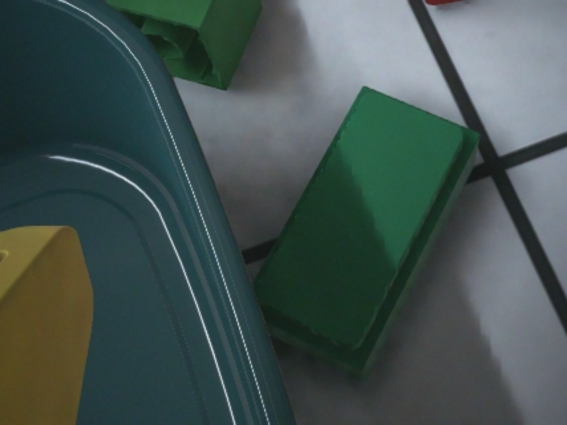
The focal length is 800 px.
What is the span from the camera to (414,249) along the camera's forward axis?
0.182m

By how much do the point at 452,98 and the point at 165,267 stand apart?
89mm

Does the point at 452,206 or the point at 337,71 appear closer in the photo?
the point at 452,206

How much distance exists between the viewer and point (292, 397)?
0.634 ft

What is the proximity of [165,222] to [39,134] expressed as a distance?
1.64 inches

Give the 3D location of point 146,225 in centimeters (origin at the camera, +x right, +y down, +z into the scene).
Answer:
(-3.6, 0.3, 21.0)

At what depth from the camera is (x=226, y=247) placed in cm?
13.7

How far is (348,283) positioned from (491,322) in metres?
0.041

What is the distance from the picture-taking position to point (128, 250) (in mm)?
207

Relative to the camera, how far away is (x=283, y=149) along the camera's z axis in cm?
21.7

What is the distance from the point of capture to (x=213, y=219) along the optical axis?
13.9 cm

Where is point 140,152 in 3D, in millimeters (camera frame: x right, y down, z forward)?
(-37, -16, 207)

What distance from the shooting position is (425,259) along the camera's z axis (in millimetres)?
197

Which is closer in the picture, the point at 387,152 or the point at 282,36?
the point at 387,152

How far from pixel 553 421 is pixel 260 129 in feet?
0.347

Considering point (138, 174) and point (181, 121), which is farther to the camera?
point (138, 174)

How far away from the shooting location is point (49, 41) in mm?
175
